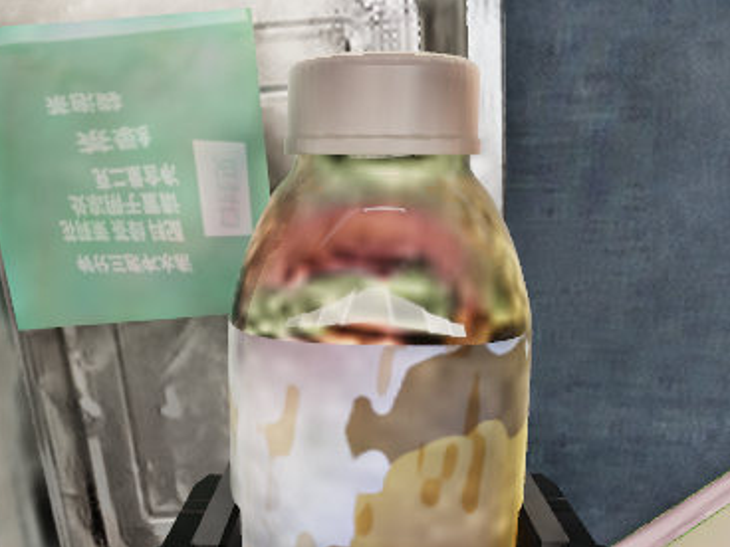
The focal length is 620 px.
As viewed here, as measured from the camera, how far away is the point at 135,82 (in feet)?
0.60

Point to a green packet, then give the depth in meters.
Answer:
[82, 167], 0.187 meters

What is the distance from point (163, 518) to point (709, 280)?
0.21 m

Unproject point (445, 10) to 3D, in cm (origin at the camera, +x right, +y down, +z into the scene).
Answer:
(2.2, -7.4, 18.4)

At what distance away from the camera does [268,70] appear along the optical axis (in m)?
0.19

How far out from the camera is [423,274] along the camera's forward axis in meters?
0.10

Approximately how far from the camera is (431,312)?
0.10 meters

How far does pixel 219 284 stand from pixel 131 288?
28 mm

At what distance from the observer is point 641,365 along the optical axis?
22.0 cm

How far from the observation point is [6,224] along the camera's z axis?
0.630ft

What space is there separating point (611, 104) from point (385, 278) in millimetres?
134

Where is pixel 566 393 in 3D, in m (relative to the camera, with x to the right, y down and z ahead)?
(0.070, 0.043, 0.220)

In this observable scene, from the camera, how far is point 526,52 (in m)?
0.20

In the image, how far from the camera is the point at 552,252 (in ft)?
0.69
